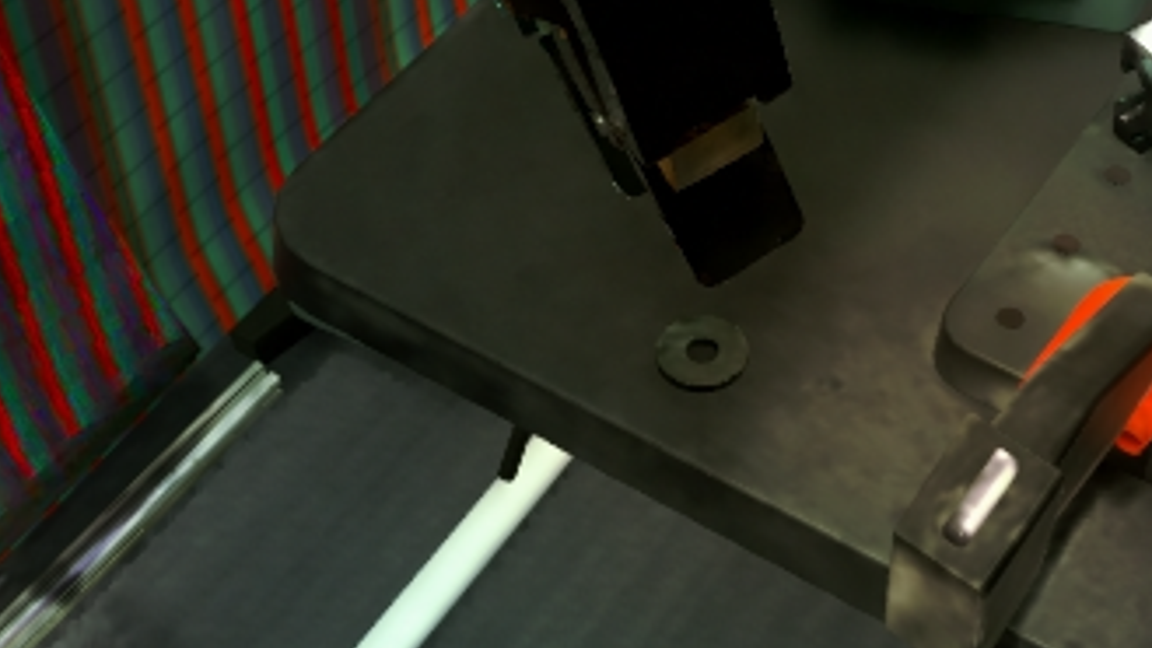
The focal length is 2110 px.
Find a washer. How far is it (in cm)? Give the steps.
Location: (712, 380)
Edges: (655, 353), (748, 353)
Span in pixels = 748 - 655 = 93 px
Real span ≈ 1.9 cm
Depth = focal length × real span / span in pixels = 2110 × 1.9 / 93 = 43.1 cm
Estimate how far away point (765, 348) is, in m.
0.435
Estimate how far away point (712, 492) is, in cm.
41.5
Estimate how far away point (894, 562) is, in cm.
35.1
